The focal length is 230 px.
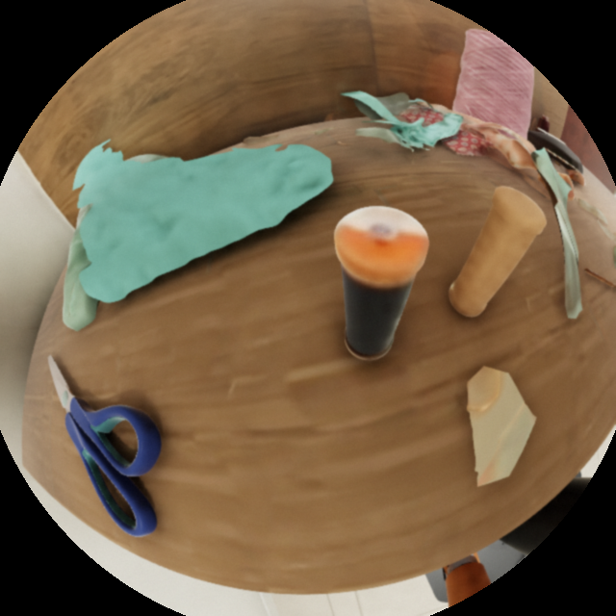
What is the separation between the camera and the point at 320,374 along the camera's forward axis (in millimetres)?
91

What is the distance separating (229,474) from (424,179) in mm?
230

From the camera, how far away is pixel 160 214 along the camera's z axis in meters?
0.145

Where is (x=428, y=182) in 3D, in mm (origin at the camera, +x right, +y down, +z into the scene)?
(97, -101, 146)

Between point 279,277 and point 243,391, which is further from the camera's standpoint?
point 279,277

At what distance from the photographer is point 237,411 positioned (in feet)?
0.291

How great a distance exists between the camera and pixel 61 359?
0.130 meters

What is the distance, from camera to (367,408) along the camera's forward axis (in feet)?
0.265

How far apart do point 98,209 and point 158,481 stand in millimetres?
240

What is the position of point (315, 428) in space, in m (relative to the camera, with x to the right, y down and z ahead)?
(0.003, 0.047, 0.081)

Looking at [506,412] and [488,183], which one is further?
[488,183]

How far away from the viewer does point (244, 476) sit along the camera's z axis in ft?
0.241

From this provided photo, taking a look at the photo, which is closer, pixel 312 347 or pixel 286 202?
pixel 312 347

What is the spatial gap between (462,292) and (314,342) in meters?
0.070

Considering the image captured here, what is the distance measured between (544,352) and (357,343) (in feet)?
0.342

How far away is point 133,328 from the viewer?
0.409ft

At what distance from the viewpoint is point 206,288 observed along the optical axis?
128 mm
